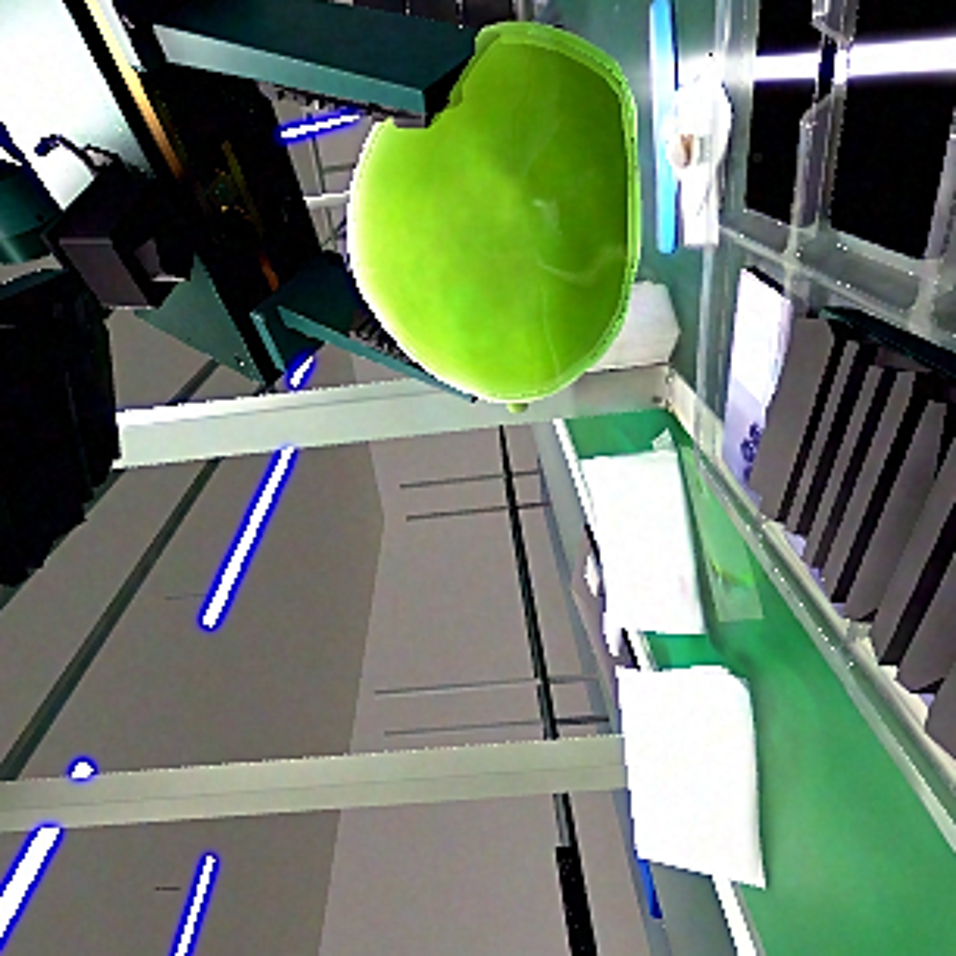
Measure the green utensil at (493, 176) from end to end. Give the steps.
Real size ≈ 7.0 cm
Edge pixels: (493, 25), (493, 399)
Apparent size = 399 - 25 = 374 px
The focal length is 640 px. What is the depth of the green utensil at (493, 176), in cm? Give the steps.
Depth = focal length · real size / apparent size = 640 · 7.0 / 374 = 12.0 cm
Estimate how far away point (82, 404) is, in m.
0.072
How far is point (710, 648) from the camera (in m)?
0.688
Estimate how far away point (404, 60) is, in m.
0.116
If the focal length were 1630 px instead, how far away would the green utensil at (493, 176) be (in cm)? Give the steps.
Depth = focal length · real size / apparent size = 1630 · 7.0 / 374 = 30.5 cm
